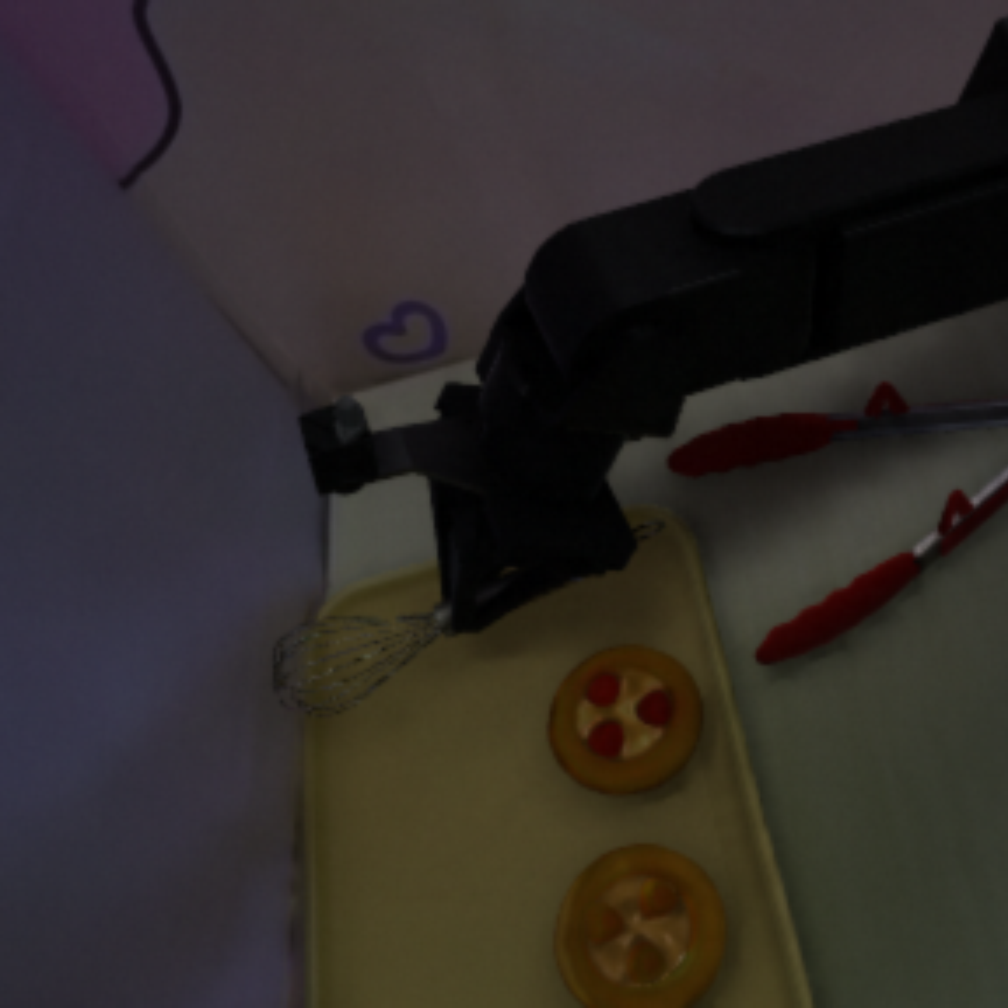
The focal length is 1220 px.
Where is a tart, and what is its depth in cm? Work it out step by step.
Position in the image: (610, 750)
Edges: (601, 793), (649, 647)
Size in the image = sqrt((649 - 601)**2 + (793 - 647)**2) = 154 px
Real size ~ 7.2 cm
Distance = focal length * real size / size in the image = 1220 * 7.2 / 154 = 57.0 cm
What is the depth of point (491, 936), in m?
0.54
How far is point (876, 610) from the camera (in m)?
0.58
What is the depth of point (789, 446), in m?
0.65
